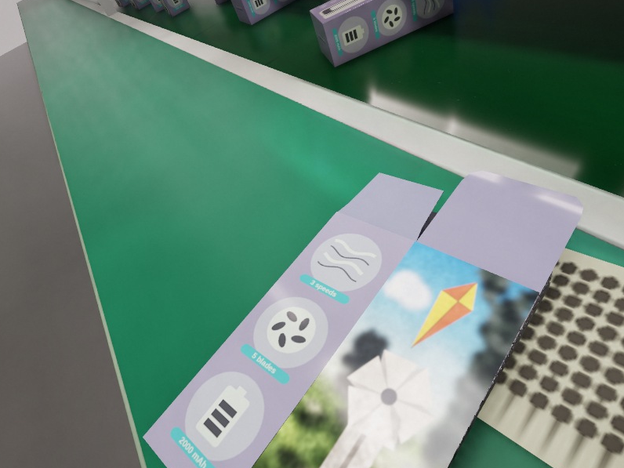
* **the flat lilac box at 392,391 distance from lens (mm):** 197
* **viewer distance to the spot at pixel 453,302 (mm):** 220
* **estimated depth of the spot at pixel 600,44 (mm):** 436
* **the spot at pixel 141,16 camera depth (mm):** 1421
* **the spot at pixel 362,180 distance to camera (mm):** 396
* **the spot at pixel 331,125 camera depth (mm):** 485
* **distance from camera to the spot at pixel 292,43 (mm):** 742
* **est. distance the spot at pixel 292,43 to the flat lilac box at 392,391 (mm):** 701
